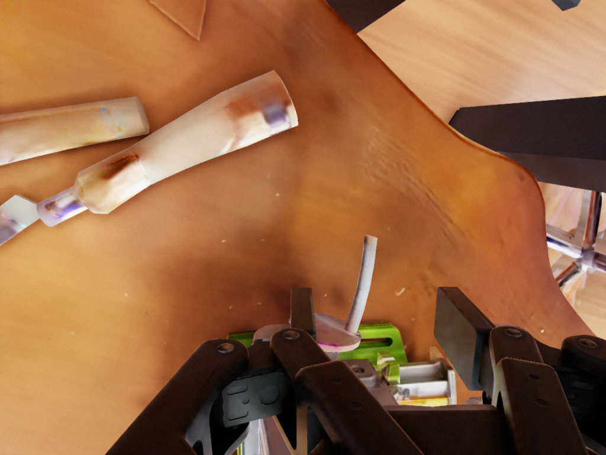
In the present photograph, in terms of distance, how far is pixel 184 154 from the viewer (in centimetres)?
24.2

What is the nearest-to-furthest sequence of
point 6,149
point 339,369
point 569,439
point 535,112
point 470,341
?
point 569,439
point 339,369
point 470,341
point 6,149
point 535,112

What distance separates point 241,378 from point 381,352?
0.179 meters

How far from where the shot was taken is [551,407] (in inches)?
3.32

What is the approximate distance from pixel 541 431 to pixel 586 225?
1213 millimetres

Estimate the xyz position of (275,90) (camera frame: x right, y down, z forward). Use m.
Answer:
(-0.016, -0.077, 0.235)

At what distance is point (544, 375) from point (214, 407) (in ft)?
0.271

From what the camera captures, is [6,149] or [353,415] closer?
[353,415]

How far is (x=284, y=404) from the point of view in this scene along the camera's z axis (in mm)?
118

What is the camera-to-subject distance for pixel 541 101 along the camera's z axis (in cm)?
78.6

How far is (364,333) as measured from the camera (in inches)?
12.23

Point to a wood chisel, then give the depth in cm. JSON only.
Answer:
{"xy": [205, 124], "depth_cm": 23.7}

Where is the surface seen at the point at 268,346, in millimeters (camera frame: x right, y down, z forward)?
(-10, 36, 126)

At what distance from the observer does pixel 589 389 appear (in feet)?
0.373

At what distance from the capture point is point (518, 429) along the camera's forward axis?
0.080 metres

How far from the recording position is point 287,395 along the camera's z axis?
118 mm

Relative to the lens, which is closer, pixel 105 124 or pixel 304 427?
pixel 304 427

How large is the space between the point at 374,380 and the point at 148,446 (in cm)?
18.2
